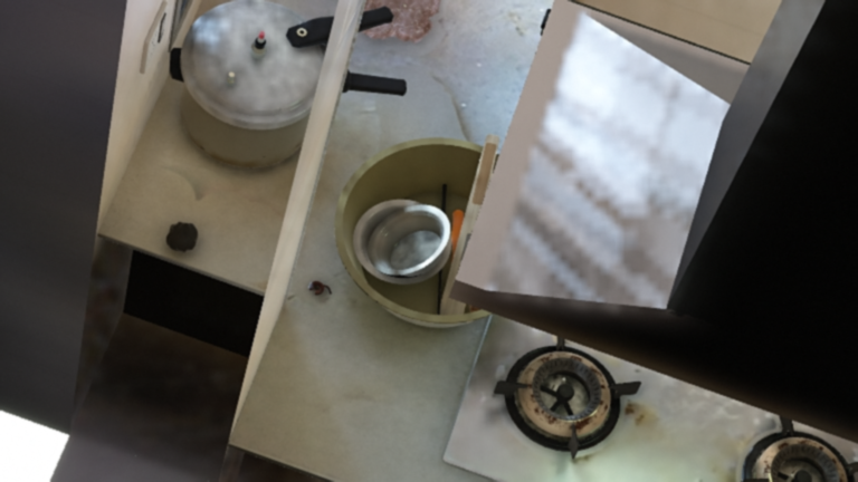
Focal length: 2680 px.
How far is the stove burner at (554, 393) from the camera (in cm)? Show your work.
Physical span ≈ 15.0 cm
Opposite edges: (518, 393), (609, 393)
Apparent span = 609 − 518 = 91 px
Distance = focal length × physical span / apparent span = 2680 × 15.0 / 91 = 441.8 cm
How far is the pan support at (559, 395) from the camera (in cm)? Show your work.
Physical span ≈ 19.3 cm
Opposite edges: (510, 369), (614, 426)
Apparent span = √((614 − 510)² + (426 − 369)²) = 119 px
Distance = focal length × physical span / apparent span = 2680 × 19.3 / 119 = 434.7 cm
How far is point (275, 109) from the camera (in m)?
4.339
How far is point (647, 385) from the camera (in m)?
4.396
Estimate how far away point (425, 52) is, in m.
4.665
